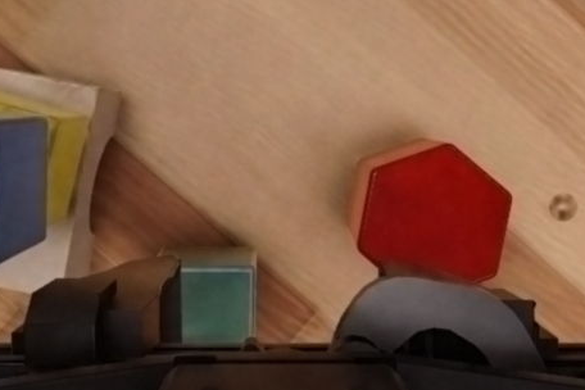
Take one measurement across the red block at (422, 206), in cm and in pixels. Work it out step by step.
Actual span ~ 4.6 cm
Endpoints: (351, 193), (507, 222)
Apparent span = sqrt((507 - 351)**2 + (222 - 193)**2) = 159 px
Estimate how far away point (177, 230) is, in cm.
23.1
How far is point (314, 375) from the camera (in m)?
0.085
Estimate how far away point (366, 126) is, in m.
0.228
